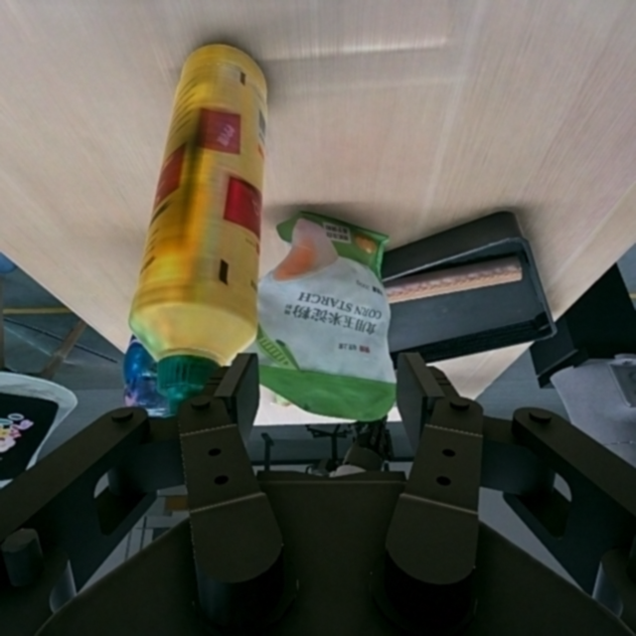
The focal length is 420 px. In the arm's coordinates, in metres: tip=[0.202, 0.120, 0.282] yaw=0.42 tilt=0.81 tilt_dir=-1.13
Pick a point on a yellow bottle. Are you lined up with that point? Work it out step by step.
Yellow bottle: pixel (196, 219)
Going straight down, the gripper lands at: (316, 19)
Error right in the picture: about -0.060 m
Error up in the picture: about -0.011 m
Picture right, in the arm's axes = (cos(yaw), sin(yaw)) = (cos(0.42), sin(0.42)) = (0.913, 0.408)
Picture up, in the arm's axes = (-sin(yaw), cos(yaw)) = (-0.408, 0.913)
Move = error right * picture right + error up * picture up = -0.060 * (0.913, 0.408) + (-0.011) * (-0.408, 0.913) = (-0.050, -0.035) m
New position = tip + move = (0.202, 0.120) + (-0.050, -0.035) = (0.152, 0.085) m
Distance to move = sqrt((-0.050)^2 + (-0.035)^2) = 0.061 m
Lined up (within 0.02 m)? 0.061 >= 0.02, so no
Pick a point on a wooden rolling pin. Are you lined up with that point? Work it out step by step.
Wooden rolling pin: pixel (425, 285)
Going straight down, the gripper lands at: (316, 19)
Error right in the picture: about 0.120 m
Error up in the picture: about -0.273 m
Picture right, in the arm's axes = (cos(yaw), sin(yaw)) = (cos(0.42), sin(0.42)) = (0.913, 0.408)
Picture up, in the arm's axes = (-sin(yaw), cos(yaw)) = (-0.408, 0.913)
Move = error right * picture right + error up * picture up = 0.120 * (0.913, 0.408) + (-0.273) * (-0.408, 0.913) = (0.221, -0.200) m
New position = tip + move = (0.202, 0.120) + (0.221, -0.200) = (0.423, -0.080) m
Distance to move = sqrt(0.221^2 + (-0.200)^2) = 0.298 m
Lined up (within 0.02 m)? 0.298 >= 0.02, so no
